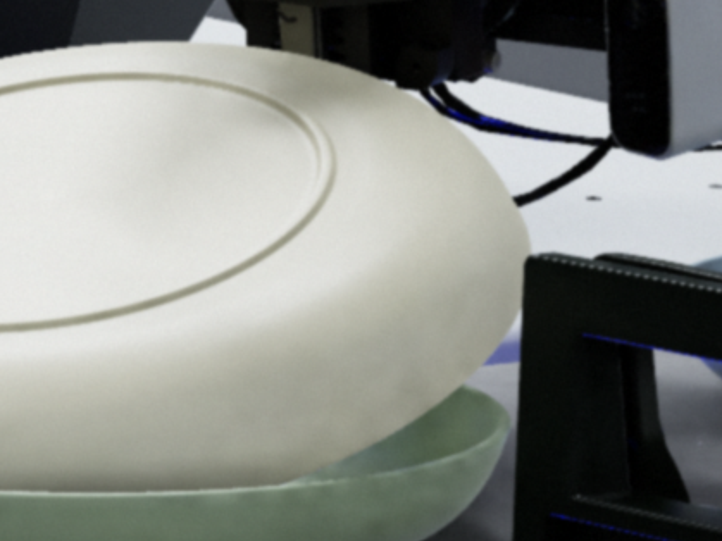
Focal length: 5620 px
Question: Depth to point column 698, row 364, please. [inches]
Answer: 56.4

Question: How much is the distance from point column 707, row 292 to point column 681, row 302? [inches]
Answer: 0.3

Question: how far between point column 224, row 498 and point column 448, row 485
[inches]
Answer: 2.4

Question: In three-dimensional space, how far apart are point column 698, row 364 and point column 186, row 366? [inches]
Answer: 13.2

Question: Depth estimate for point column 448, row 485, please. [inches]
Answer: 45.2

